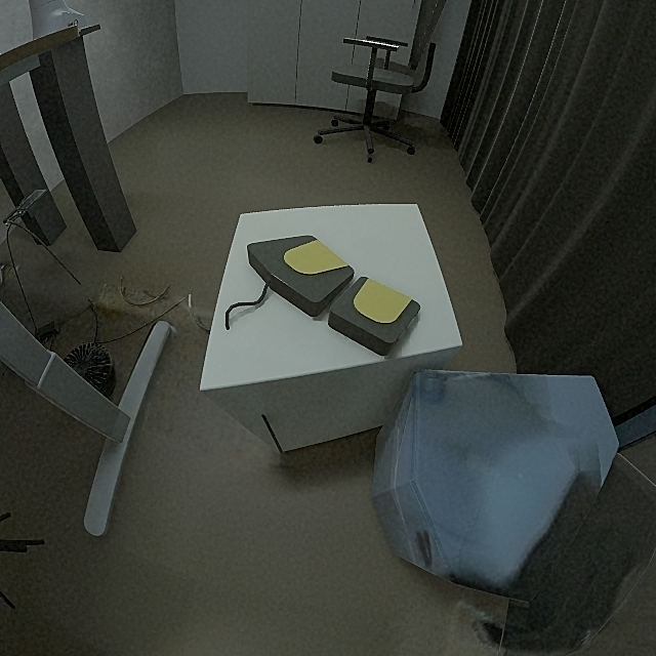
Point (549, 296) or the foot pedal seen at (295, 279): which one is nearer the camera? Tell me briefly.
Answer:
The foot pedal seen at (295, 279).
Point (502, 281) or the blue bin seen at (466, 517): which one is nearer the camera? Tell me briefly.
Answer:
The blue bin seen at (466, 517).
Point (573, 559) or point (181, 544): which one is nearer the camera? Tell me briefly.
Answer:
Point (573, 559).
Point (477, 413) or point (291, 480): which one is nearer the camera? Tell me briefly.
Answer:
Point (477, 413).
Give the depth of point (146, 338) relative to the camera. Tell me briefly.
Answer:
It's about 869 mm away.
